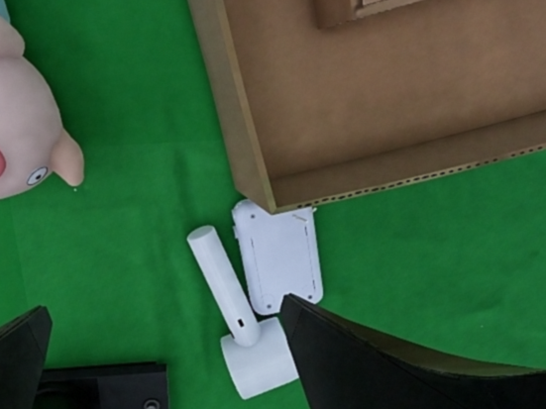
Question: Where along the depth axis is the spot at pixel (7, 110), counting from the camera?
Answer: Maybe 19.3 cm.

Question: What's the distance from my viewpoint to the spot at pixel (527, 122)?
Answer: I'd estimate 35.4 cm.

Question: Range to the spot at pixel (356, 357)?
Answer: That's 10.2 cm.

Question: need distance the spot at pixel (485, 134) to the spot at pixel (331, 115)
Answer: Approximately 11.8 cm.

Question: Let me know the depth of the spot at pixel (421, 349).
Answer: Estimated at 9.5 cm.

